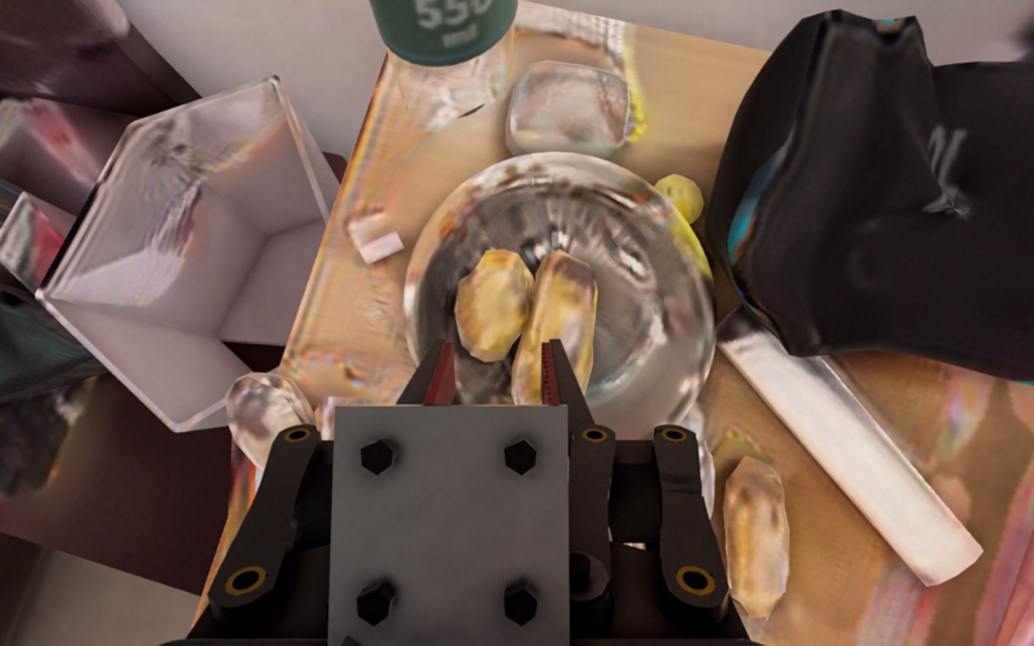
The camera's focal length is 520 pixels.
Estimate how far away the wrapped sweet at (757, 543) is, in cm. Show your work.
Real span ~ 7.1 cm
Opposite edges: (753, 458), (761, 621)
Span in pixels = sqrt((761 - 753)**2 + (621 - 458)**2) = 163 px
Distance from the camera = focal length * real span / span in pixels = 520 * 7.1 / 163 = 22.7 cm
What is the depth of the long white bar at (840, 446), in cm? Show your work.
Real span ~ 3.2 cm
Opposite edges: (820, 465), (873, 418)
Span in pixels = sqrt((873 - 820)**2 + (465 - 418)**2) = 71 px
Distance from the camera = focal length * real span / span in pixels = 520 * 3.2 / 71 = 23.4 cm
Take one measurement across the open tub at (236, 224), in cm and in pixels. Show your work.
Real span ~ 20.5 cm
Opposite edges: (124, 385), (286, 91)
Span in pixels = sqrt((286 - 124)**2 + (385 - 91)**2) = 336 px
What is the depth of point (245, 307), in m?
0.482
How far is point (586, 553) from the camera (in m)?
0.090
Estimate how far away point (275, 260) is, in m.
0.490
